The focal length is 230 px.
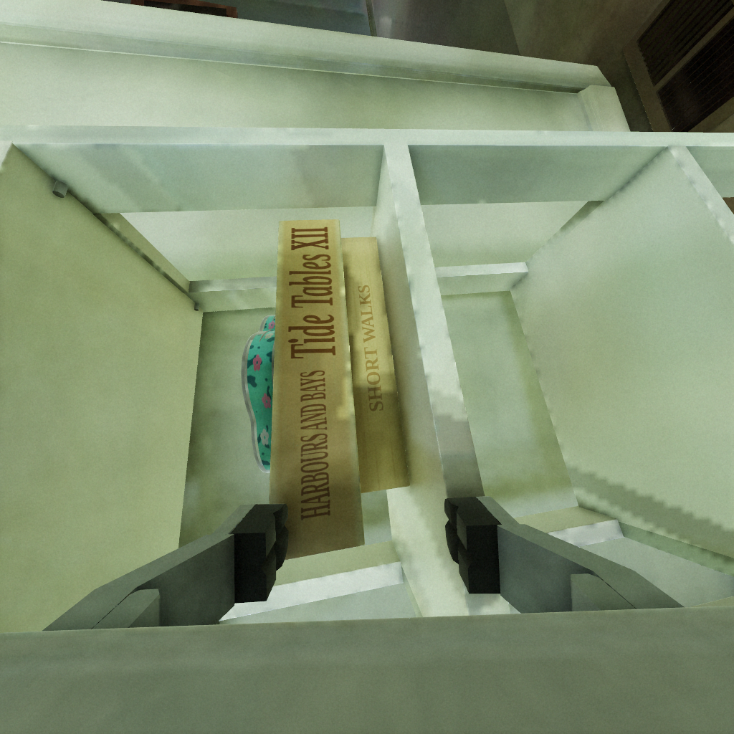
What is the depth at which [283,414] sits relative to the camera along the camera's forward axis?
4.37 inches

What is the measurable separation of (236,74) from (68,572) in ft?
2.232

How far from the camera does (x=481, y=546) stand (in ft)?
0.201

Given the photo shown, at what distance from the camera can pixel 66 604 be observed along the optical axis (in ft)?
0.453

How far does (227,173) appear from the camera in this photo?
0.157 meters

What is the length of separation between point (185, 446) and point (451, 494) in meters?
0.281

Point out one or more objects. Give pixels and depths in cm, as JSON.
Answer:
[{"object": "flower-shaped box", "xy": [249, 411], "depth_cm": 12.8}, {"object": "tan book", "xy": [326, 477], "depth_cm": 10.3}]

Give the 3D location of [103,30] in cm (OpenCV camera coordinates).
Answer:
(-40.8, -52.1, 35.6)

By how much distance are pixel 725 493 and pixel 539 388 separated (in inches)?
8.21

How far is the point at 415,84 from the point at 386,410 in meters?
0.644

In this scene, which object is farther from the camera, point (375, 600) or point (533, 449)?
point (533, 449)

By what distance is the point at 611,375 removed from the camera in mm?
225

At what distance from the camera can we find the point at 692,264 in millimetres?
170

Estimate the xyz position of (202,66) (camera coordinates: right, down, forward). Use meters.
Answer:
(-0.279, -0.510, 0.390)

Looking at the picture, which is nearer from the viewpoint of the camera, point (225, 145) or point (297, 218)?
point (225, 145)

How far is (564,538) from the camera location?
222 millimetres

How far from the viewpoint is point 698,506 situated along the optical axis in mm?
175

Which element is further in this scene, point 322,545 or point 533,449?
point 533,449
